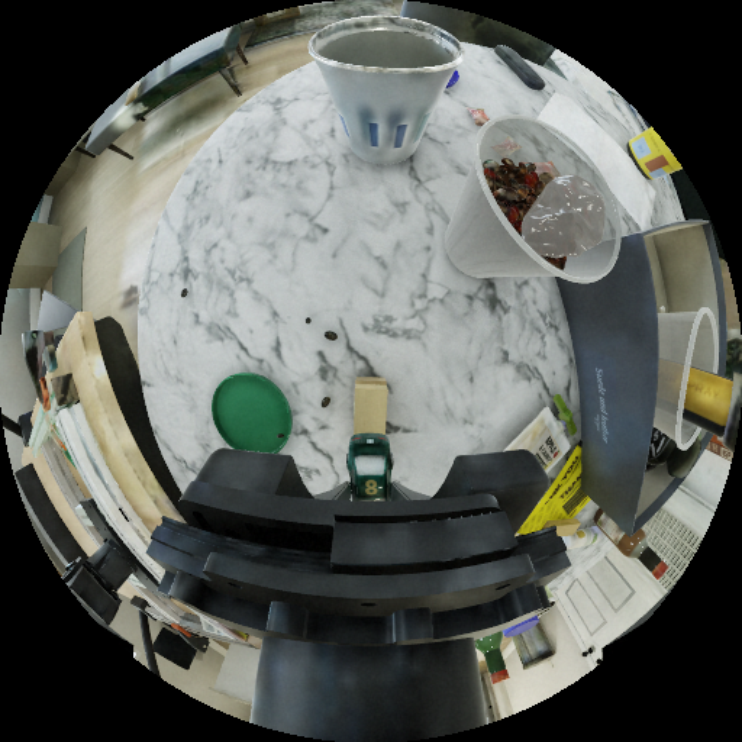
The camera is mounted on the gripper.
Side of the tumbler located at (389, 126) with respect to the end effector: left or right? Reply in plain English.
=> The lateral correction needed for the tumbler located at (389, 126) is to the right.
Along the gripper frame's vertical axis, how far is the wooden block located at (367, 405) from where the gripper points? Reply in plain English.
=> The up/down offset of the wooden block located at (367, 405) from the tool axis, in the tool frame, is 2.4 cm up.
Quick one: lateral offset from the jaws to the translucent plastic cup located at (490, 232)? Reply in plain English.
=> I need to move sideways to line up with the translucent plastic cup located at (490, 232), and the move is 6.0 cm right.
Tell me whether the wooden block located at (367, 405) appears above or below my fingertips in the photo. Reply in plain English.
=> In the photo, the wooden block located at (367, 405) is above the fingertips.
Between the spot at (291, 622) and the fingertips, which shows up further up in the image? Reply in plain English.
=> The fingertips are further up in the image.
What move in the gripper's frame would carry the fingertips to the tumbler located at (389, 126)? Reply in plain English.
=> The fingertips will meet the tumbler located at (389, 126) after a gripper-frame move of 1.4 cm right, 23.3 cm up and 7.9 cm forward.
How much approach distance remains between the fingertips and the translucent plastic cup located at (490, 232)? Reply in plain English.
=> Projected onto the approach axis, the distance from the fingertips to the translucent plastic cup located at (490, 232) comes to 1.8 cm.
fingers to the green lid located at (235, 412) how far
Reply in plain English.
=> Measured at the fingertips, my distance to the green lid located at (235, 412) is 15.4 cm.
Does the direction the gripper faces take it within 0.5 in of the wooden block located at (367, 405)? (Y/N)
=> N.
